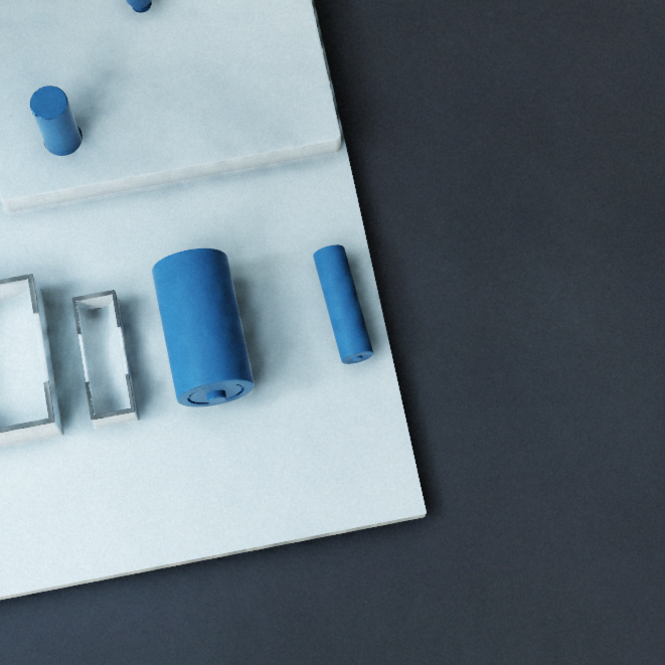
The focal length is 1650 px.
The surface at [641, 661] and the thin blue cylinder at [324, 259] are 8.3 in apart.
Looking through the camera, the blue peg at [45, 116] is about 26.8 in away.
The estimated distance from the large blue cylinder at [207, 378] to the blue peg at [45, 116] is 5.1 in.
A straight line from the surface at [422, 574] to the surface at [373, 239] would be 5.8 in long.
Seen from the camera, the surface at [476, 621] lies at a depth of 26.3 in.
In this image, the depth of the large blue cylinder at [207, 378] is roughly 26.0 in.
